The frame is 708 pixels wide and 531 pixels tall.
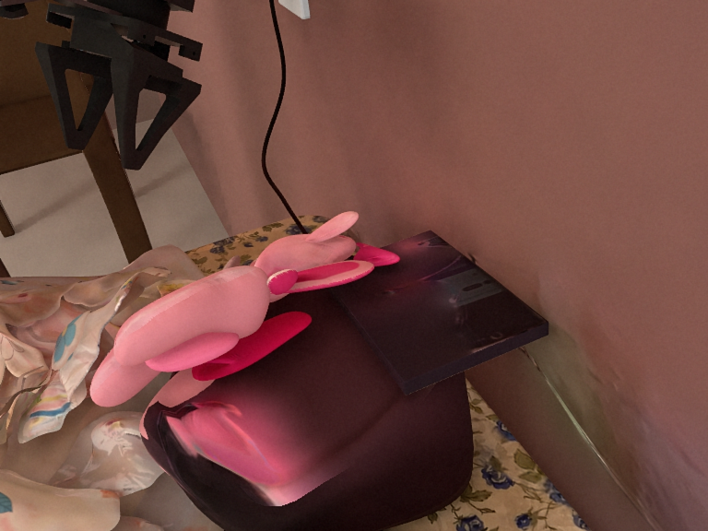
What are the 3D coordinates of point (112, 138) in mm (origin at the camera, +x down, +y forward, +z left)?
(-346, 1747, 658)

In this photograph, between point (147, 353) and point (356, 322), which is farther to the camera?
point (356, 322)

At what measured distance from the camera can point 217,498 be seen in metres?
0.406

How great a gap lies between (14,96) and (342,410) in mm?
2003

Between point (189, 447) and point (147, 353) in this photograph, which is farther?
point (189, 447)

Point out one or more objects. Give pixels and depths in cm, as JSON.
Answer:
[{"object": "black power cord", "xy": [275, 187], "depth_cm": 70.8}, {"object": "dark rectangular slab", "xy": [432, 285], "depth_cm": 50.0}, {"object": "pink plush toy", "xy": [210, 328], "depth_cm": 41.5}]

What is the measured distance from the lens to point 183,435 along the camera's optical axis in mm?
424

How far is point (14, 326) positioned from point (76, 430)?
0.579ft

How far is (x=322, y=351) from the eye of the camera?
0.481 metres

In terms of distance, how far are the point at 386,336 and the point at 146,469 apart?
0.211 m

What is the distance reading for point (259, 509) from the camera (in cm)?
39.8

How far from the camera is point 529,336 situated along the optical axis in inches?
17.23

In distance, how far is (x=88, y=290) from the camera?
0.664 metres

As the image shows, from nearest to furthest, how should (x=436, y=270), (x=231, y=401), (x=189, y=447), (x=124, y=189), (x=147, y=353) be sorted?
1. (x=147, y=353)
2. (x=189, y=447)
3. (x=231, y=401)
4. (x=436, y=270)
5. (x=124, y=189)

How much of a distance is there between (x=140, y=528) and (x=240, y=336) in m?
0.164

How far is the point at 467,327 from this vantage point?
448 mm

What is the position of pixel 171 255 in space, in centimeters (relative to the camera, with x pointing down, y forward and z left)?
(-1.1, 75.2, 21.4)

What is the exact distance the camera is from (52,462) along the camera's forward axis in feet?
1.673
